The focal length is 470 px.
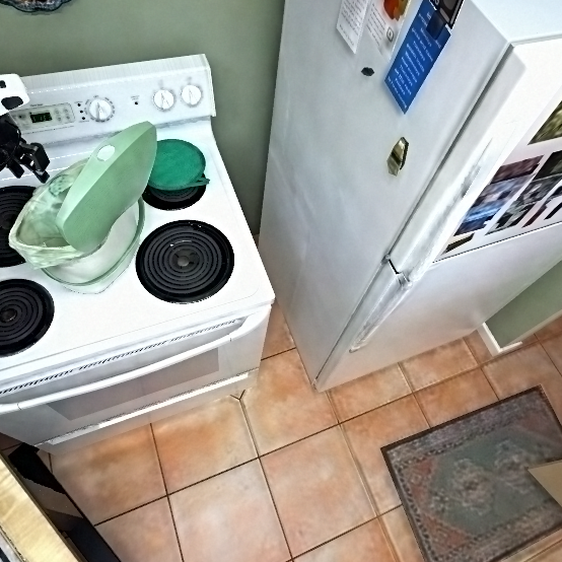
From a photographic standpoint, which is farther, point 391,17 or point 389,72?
point 389,72

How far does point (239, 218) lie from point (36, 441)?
3.121 ft

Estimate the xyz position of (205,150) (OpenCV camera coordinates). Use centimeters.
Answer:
(-22.6, -39.1, 138.9)

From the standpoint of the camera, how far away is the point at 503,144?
65.2cm

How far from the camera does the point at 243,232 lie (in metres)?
1.27

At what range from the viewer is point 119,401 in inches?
57.72

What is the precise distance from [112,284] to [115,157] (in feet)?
1.45

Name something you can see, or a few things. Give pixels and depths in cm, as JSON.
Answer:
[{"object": "refrigerator door", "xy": [450, 300], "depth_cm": 141.5}, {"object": "freezer door", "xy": [547, 147], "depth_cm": 73.7}, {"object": "large coil stove burner", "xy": [183, 278], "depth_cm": 118.2}, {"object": "oven bottom drawer", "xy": [226, 385], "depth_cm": 178.4}, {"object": "white waste bin", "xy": [92, 228], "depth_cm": 85.8}]

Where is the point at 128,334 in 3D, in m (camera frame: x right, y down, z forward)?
(-0.352, 0.121, 1.113)

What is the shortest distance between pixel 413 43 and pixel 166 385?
3.931ft

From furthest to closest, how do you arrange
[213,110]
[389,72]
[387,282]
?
[213,110], [387,282], [389,72]

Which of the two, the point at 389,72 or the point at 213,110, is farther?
the point at 213,110

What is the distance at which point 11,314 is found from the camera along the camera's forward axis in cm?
110.0

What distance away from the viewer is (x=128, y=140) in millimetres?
832

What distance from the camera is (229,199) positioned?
1312 mm

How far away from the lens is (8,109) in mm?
804

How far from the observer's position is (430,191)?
2.655 ft

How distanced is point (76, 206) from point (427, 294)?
2.912 feet
